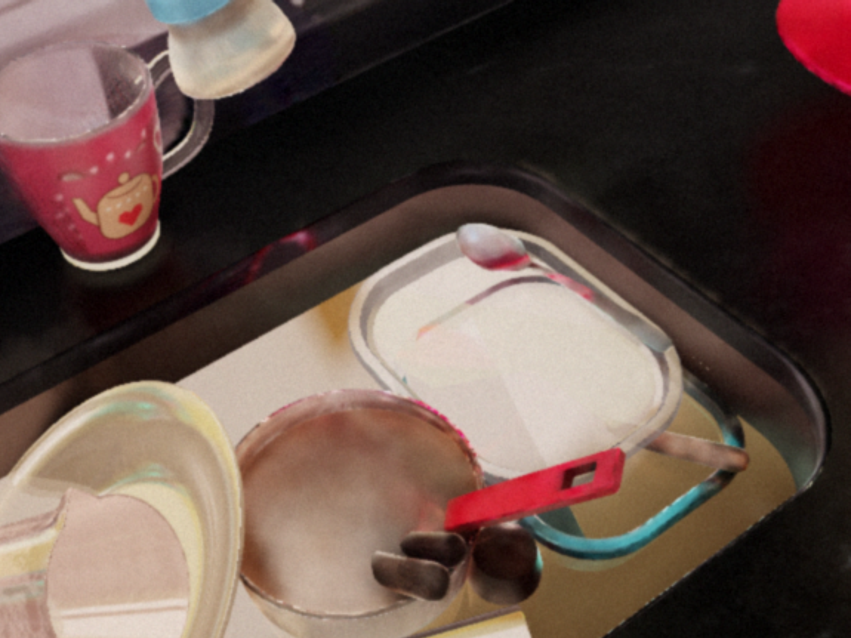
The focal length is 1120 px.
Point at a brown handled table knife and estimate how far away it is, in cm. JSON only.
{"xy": [674, 444], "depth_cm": 59.0}
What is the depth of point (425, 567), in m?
0.49
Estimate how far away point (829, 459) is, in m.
0.52
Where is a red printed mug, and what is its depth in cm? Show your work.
Location: (99, 136)
Endpoints: (36, 49), (158, 202)
Span in pixels = sqrt((158 - 36)^2 + (202 - 49)^2) = 196 px
True span ≈ 10.6 cm
Distance from the camera = focal length * true span / span in pixels = 1120 * 10.6 / 196 = 60.6 cm
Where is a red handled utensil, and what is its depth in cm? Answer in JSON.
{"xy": [555, 489], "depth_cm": 49.1}
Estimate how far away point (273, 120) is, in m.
0.73
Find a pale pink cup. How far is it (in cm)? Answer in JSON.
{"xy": [123, 557], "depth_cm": 54.3}
